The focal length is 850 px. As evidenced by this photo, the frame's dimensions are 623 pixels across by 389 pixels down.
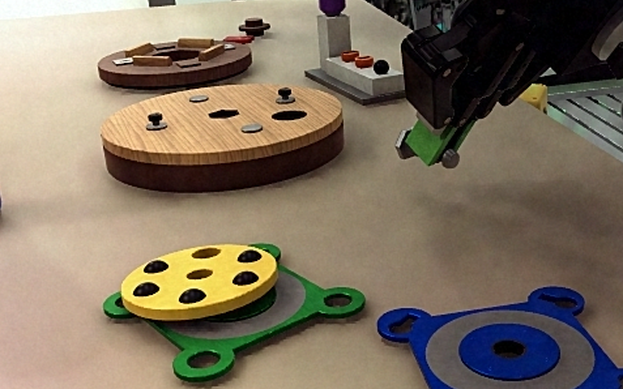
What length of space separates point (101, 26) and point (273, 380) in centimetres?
93.2

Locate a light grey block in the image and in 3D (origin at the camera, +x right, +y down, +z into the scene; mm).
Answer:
(370, 88), at (51, -93, 735)

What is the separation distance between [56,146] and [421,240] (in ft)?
1.127

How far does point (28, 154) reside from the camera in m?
0.672

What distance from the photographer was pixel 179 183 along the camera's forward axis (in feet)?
1.854

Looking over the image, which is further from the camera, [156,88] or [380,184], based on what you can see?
[156,88]

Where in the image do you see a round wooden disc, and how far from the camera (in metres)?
(170, 150), 0.563 metres

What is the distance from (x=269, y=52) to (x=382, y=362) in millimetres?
648

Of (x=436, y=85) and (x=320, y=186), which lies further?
(x=320, y=186)

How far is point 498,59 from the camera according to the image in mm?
438

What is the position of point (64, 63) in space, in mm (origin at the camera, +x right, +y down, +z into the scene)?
(-277, -148, 980)

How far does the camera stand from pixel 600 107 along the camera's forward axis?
109.7 centimetres

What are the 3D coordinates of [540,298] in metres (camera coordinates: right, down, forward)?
(0.107, 0.049, 0.391)

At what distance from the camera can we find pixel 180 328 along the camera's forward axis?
0.394m

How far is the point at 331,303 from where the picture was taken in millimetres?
414

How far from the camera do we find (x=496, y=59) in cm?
43.9

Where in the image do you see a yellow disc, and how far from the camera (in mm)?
[163,286], 412 mm

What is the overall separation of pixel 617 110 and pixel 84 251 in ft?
2.634

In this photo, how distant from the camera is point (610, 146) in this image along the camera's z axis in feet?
3.149

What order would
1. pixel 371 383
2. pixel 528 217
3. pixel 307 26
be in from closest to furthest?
1. pixel 371 383
2. pixel 528 217
3. pixel 307 26
